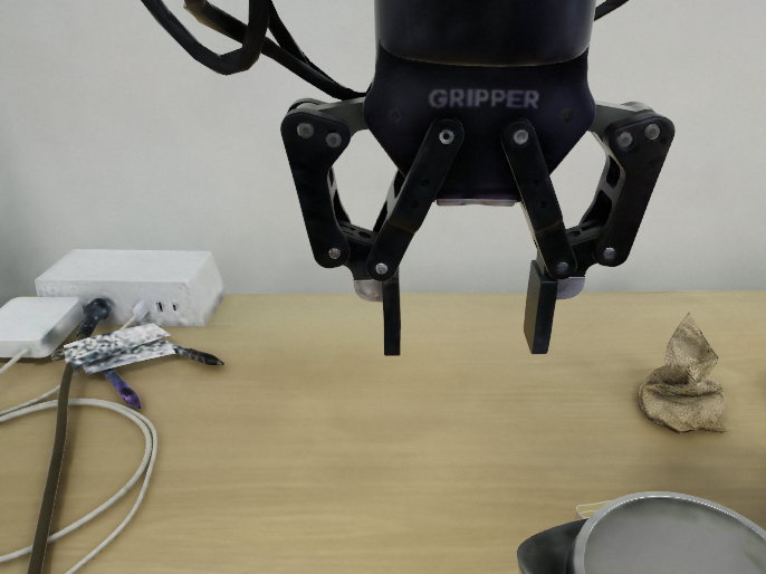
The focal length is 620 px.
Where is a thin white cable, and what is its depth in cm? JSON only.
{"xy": [96, 551], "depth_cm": 43.8}
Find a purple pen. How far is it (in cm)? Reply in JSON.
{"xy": [112, 373], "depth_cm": 60.6}
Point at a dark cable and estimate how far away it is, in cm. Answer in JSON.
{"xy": [108, 344], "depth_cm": 62.0}
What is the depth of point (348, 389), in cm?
60.1
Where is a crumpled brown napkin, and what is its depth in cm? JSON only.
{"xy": [692, 398], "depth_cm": 56.5}
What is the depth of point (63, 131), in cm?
75.4
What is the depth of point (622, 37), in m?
0.71
